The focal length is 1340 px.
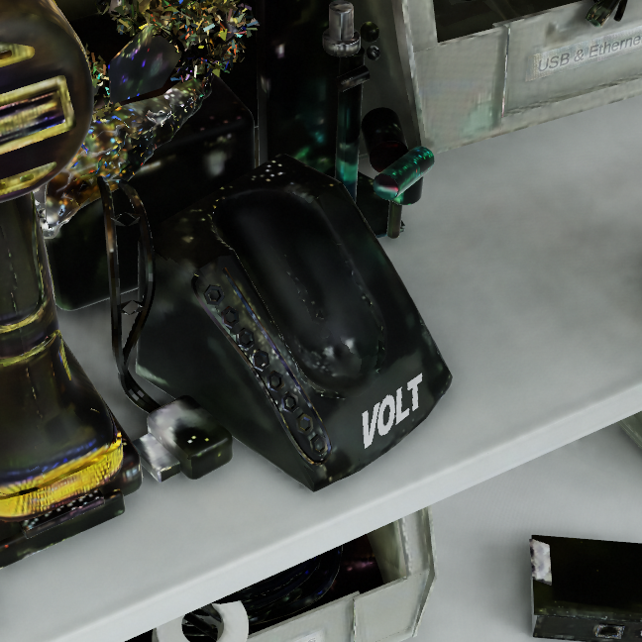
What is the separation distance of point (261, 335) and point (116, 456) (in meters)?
0.070

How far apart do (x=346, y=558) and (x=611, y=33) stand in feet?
1.132

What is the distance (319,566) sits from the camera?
2.606ft

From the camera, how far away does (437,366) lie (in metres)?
0.542

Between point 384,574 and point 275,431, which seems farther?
point 384,574

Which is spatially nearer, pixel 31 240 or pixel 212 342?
pixel 31 240

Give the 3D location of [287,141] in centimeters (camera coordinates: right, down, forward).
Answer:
(-1.5, -8.1, 61.8)

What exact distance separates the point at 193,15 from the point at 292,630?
1.229 feet

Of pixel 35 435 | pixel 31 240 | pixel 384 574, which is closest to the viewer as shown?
pixel 31 240

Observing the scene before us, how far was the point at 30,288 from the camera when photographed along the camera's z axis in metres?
0.427

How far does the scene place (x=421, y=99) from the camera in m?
0.591

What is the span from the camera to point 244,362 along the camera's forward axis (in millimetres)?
495

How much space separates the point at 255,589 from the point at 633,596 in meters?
0.248

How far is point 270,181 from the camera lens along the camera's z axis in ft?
1.724

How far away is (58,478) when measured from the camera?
460 millimetres

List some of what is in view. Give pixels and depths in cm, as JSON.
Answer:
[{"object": "black tool battery charger", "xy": [269, 337], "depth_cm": 49.9}, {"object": "small black box", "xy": [599, 609], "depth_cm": 82.2}, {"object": "gold tinsel garland", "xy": [190, 24], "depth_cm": 51.0}]

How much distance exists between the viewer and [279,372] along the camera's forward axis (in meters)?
0.500

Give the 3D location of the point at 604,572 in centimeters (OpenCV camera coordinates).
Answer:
(17.9, 15.8, 84.3)
